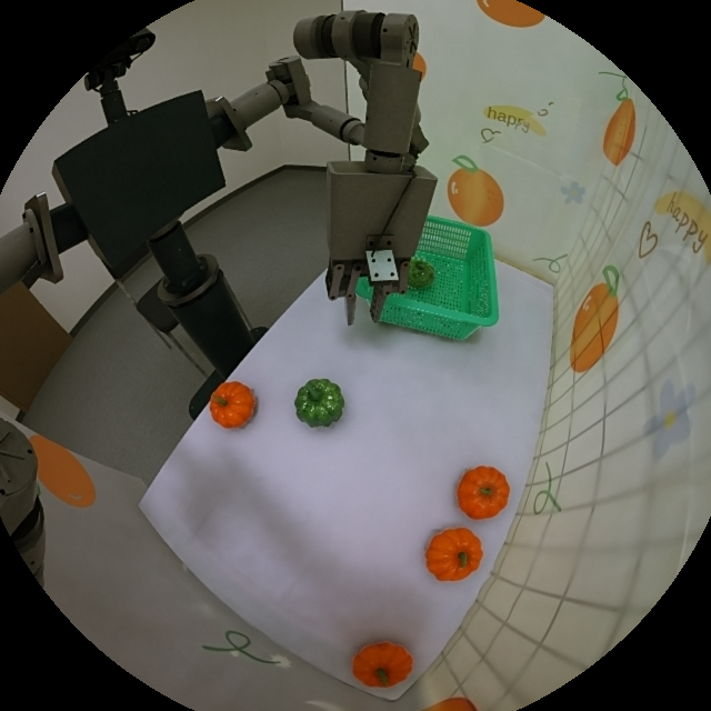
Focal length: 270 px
Question: How far from the camera would you say the orange pumpkin at (478, 500) is? (in m)
Answer: Approx. 0.311 metres.

Question: Find the distance between the spot at (171, 211) and the camera. (in m)
Answer: Approx. 0.346 metres.

Question: I'd like the distance from the camera to the green plastic basket at (473, 273). (in m)
Answer: Approx. 0.581 metres.

Question: How far is the orange pumpkin at (478, 500) located from the green plastic basket at (473, 273)? (in m)
Answer: Approx. 0.494 metres.

Question: How far does the camera sit from the green pumpkin at (319, 411)? (in m)
Answer: Approx. 0.398 metres.

Question: Which object has the greater depth, the spot at (169, 511) or the spot at (513, 349)?
Answer: The spot at (513, 349).

Question: In this picture, how far from the camera is the spot at (244, 502)? (in m)
Answer: Approx. 0.361 metres.

